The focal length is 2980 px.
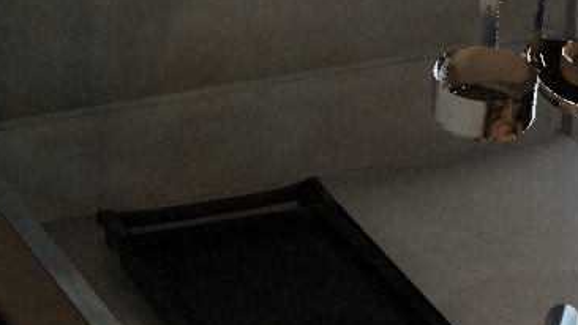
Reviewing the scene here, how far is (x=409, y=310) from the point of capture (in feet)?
8.63

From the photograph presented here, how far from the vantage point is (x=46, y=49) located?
9.152 ft

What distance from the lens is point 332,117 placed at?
2920 millimetres

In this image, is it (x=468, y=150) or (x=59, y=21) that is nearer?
(x=59, y=21)

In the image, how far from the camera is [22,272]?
2.58 meters

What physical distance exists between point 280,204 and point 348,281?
0.21 meters

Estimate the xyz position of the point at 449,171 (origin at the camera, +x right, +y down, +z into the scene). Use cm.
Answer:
(15.8, 0.9, 294.9)

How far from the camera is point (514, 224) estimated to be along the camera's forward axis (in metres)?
2.84

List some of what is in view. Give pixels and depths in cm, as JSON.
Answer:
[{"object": "large hanging utensil", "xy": [476, 90], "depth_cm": 213.0}]

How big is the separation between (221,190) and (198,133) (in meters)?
0.07

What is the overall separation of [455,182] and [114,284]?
0.39m

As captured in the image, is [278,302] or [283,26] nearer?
[278,302]

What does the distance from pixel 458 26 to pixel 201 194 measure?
0.31 metres

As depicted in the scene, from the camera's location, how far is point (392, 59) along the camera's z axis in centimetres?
293.7

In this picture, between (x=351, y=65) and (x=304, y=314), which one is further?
(x=351, y=65)

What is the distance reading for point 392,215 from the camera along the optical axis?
112.41 inches

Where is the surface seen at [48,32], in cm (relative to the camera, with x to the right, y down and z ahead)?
(-22.5, -12.2, 278.3)

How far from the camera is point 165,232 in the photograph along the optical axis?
2.75 meters
